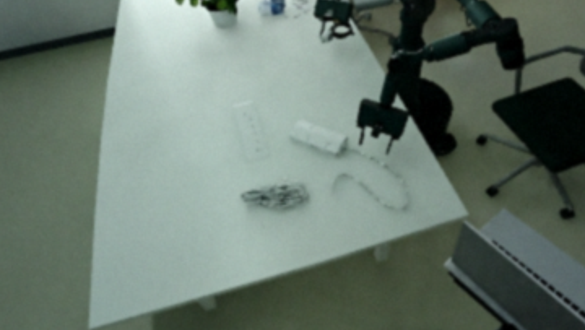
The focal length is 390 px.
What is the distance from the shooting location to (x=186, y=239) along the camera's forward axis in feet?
4.175

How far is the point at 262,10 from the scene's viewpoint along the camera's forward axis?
6.461 feet

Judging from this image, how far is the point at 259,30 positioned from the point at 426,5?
2.611 feet

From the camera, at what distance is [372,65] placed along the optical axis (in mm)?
1690

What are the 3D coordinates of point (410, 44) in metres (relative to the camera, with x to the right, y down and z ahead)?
(0.552, -0.563, 1.800)

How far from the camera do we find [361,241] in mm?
1201

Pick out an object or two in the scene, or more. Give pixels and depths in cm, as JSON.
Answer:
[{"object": "white power strip", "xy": [312, 135], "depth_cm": 144.3}, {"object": "white coiled cable", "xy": [283, 186], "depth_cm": 130.7}, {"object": "laptop computer", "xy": [528, 265], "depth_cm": 91.7}]

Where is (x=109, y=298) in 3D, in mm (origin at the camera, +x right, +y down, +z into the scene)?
(-551, 402, 1181)

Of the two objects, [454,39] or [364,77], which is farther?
[364,77]

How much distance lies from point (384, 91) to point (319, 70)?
59.6 centimetres

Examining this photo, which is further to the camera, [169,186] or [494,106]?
[494,106]

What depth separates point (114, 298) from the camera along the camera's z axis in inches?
46.43

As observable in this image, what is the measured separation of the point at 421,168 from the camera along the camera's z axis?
4.399 ft

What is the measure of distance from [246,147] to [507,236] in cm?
92.4

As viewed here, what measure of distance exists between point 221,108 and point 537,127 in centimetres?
145.0

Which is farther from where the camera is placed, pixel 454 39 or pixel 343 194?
pixel 343 194

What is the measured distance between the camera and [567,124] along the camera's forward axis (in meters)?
1.771

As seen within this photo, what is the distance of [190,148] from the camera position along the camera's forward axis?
1.509m
